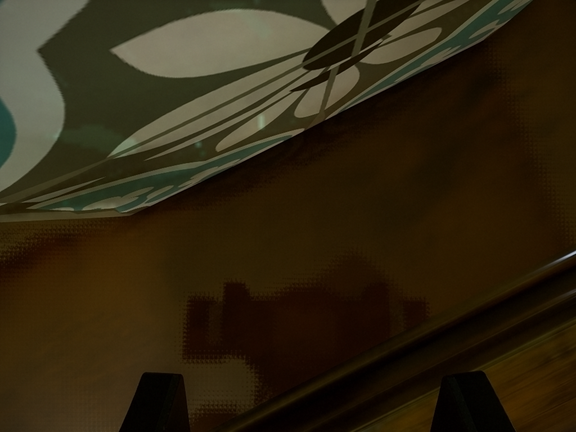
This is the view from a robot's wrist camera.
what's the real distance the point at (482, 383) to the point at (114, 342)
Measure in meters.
approximately 0.094 metres
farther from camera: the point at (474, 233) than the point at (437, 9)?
yes
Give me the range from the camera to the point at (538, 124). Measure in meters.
approximately 0.114 metres
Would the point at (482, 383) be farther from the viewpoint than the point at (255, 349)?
no
